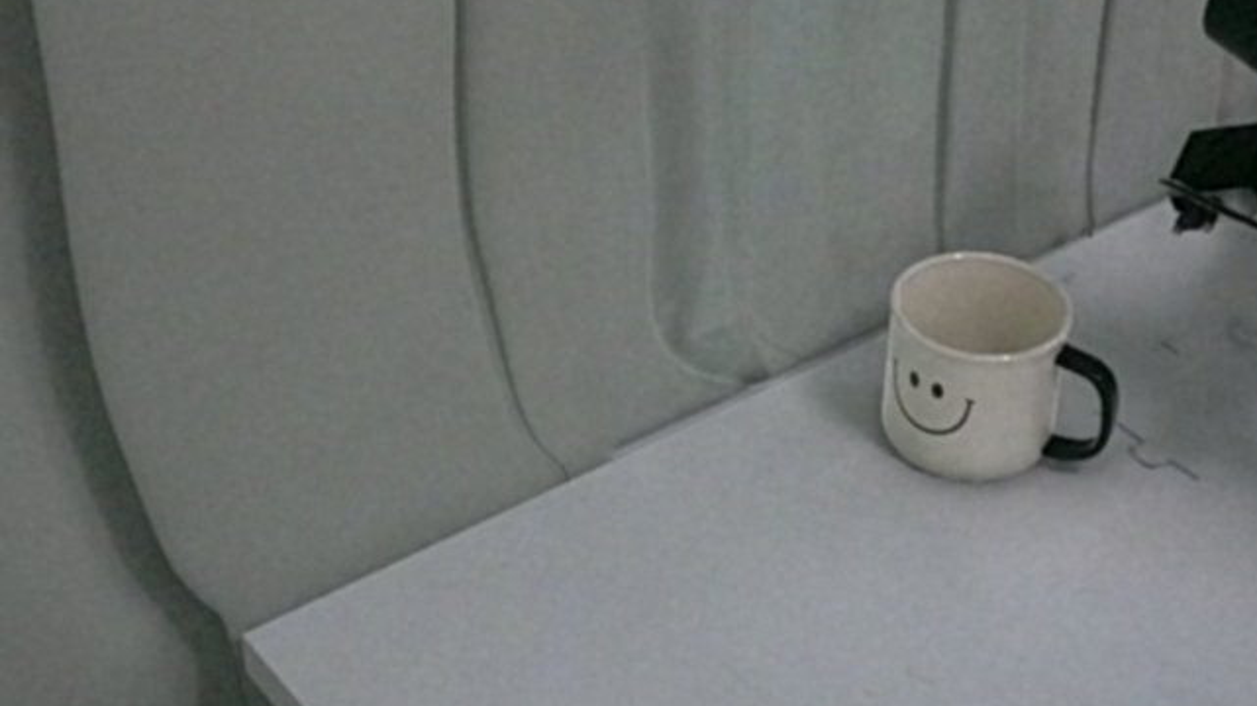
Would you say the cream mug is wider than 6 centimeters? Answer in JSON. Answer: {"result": true}
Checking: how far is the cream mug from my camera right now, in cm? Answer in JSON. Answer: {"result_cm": 113.2}
